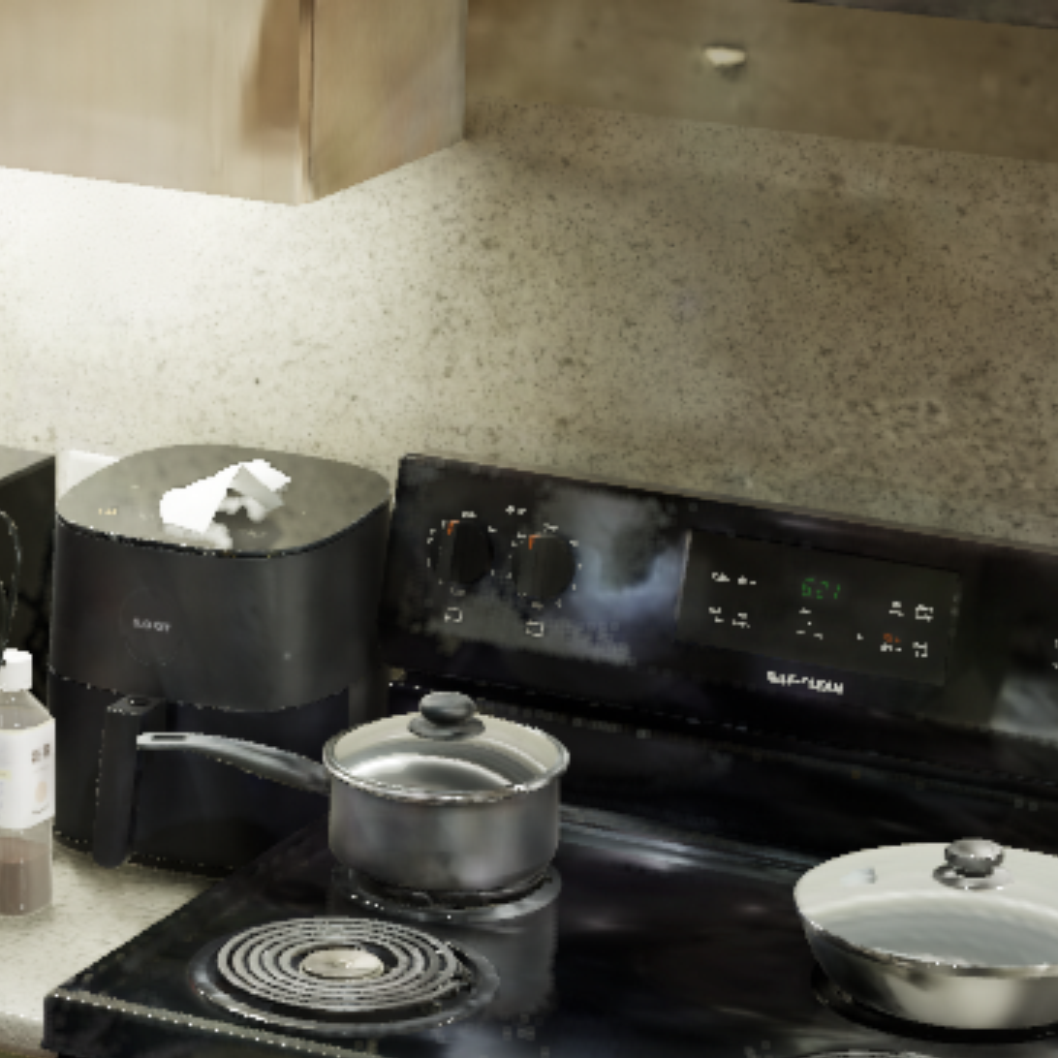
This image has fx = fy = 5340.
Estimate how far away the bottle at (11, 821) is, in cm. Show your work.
Real size ≈ 18.8 cm
Edges: (11, 689), (11, 918)
Apparent size = 918 − 689 = 229 px
Distance from the camera = focal length × real size / apparent size = 5340 × 18.8 / 229 = 438.4 cm
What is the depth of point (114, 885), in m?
4.398
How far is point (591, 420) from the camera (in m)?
4.436
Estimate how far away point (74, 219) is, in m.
4.628
